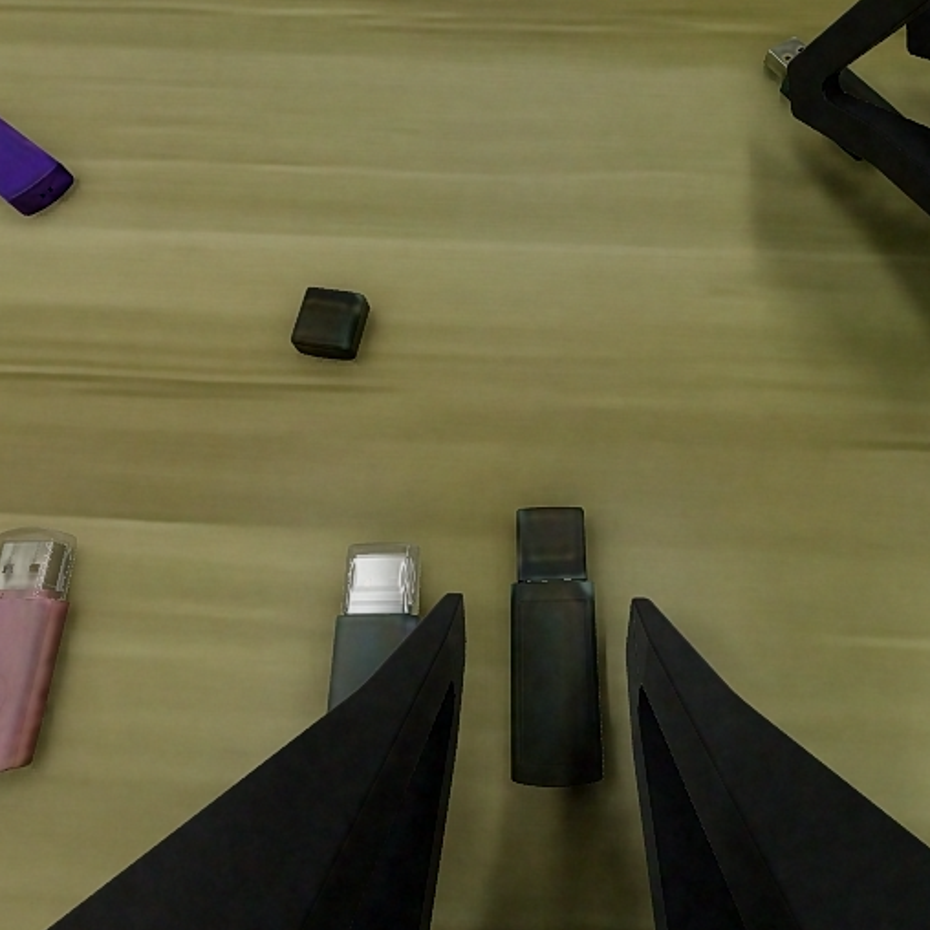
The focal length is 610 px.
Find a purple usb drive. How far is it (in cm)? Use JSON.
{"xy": [46, 183], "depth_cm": 18.1}
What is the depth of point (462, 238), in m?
0.180
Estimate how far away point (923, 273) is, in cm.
17.5
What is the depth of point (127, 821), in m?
0.130
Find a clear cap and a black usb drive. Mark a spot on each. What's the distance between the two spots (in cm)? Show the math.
Clear cap: at (24, 550), depth ~ 14.1 cm
Black usb drive: at (553, 736), depth ~ 12.7 cm
Gap across the image ~ 12.8 cm
Depth gap = 14.1 - 12.7 = 1.4 cm
Distance = sqrt(gap across the image**2 + depth gap**2) = sqrt(12.8**2 + 1.4**2) = 12.9 cm
